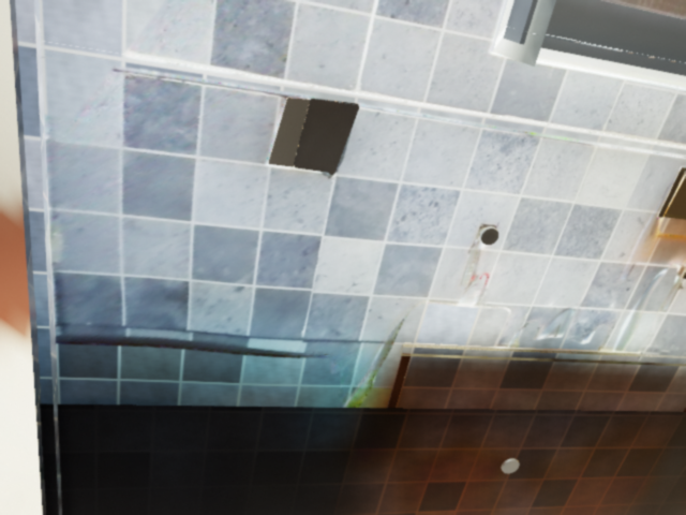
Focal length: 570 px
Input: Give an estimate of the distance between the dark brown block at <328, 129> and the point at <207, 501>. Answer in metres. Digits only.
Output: 0.84
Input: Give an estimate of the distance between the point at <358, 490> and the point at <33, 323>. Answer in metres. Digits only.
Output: 0.78
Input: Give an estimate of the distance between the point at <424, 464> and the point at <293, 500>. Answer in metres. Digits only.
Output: 0.31
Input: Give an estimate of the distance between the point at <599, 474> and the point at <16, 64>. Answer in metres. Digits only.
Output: 1.52
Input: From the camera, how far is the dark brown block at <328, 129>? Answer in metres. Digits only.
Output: 0.89
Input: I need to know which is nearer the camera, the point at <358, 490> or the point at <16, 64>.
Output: point at <16, 64>
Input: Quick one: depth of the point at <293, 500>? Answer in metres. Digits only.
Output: 1.28
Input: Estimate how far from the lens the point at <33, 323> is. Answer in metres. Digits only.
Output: 0.95
